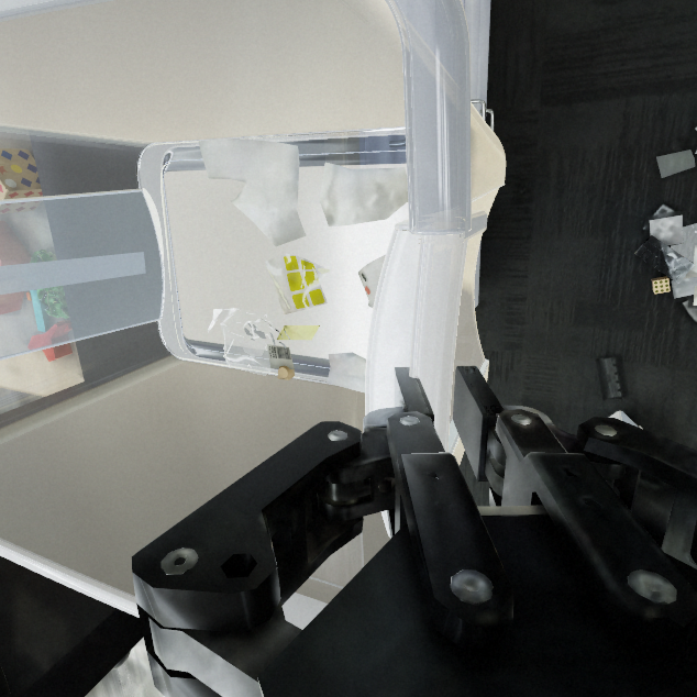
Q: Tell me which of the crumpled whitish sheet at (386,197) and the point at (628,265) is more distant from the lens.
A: The point at (628,265) is further.
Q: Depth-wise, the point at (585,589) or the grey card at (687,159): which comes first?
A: The point at (585,589) is closer.
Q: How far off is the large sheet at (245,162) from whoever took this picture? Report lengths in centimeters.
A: Looks like 45.9 centimeters.
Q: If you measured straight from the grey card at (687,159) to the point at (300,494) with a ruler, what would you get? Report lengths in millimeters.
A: Approximately 1272 millimeters.
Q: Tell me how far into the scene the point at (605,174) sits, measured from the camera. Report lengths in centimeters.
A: That's 111.9 centimeters.
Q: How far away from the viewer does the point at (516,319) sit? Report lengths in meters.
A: 1.301 meters from the camera.
